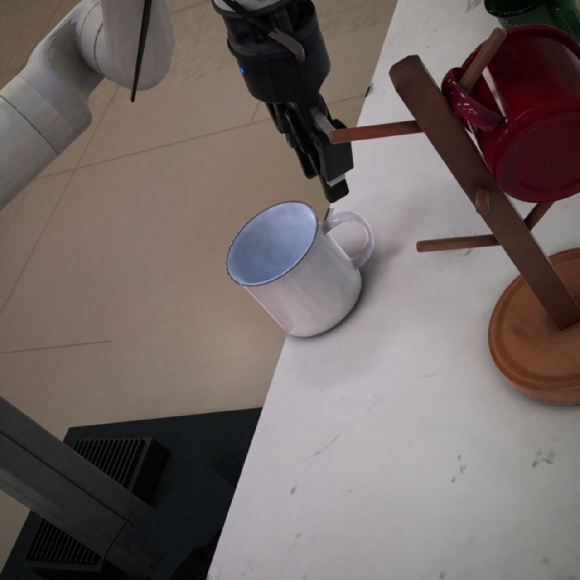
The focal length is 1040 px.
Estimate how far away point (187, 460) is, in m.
1.724
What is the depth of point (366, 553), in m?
0.859
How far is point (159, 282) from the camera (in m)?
2.237
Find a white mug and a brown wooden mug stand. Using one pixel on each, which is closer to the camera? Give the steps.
White mug: pixel (307, 288), depth ≈ 100.5 cm
Brown wooden mug stand: pixel (524, 357), depth ≈ 86.3 cm
Depths: 86.3 < 100.5
Answer: brown wooden mug stand
